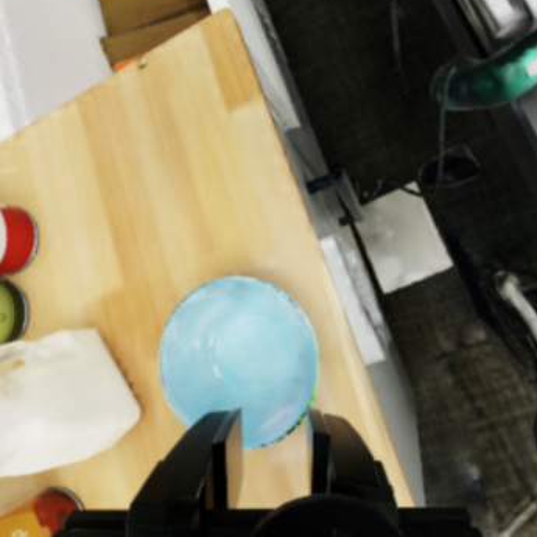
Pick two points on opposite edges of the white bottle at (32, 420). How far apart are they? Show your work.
Real size: about 5.8 cm
Edge pixels: (11, 342), (46, 469)
Apparent size = sqrt((46 - 11)^2 + (469 - 342)^2) = 132 px
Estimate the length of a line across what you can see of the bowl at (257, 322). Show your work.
Real size: about 7.3 cm
Edge pixels: (163, 330), (317, 390)
Apparent size = sqrt((317 - 163)^2 + (390 - 330)^2) = 165 px
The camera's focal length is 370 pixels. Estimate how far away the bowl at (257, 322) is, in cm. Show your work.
Depth = focal length * real size / apparent size = 370 * 7.3 / 165 = 16.4 cm
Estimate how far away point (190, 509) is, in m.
0.084
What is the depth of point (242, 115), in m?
0.197
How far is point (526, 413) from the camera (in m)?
0.634
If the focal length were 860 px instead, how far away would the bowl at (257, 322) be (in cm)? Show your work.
Depth = focal length * real size / apparent size = 860 * 7.3 / 165 = 38.0 cm
